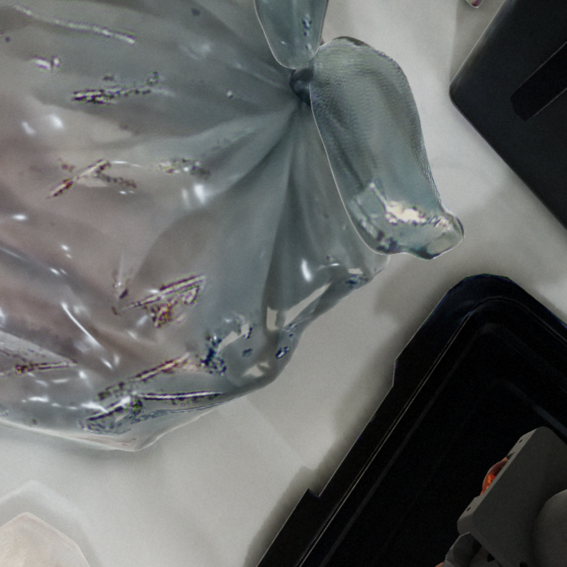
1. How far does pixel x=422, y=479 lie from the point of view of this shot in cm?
77.9
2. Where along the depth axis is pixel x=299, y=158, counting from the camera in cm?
65.2
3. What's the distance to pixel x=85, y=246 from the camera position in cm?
64.4
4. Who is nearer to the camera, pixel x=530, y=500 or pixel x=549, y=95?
pixel x=530, y=500
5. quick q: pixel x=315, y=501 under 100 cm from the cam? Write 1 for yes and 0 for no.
1
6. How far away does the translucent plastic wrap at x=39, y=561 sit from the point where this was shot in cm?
65.9
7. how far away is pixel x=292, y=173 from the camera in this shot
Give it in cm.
65.1
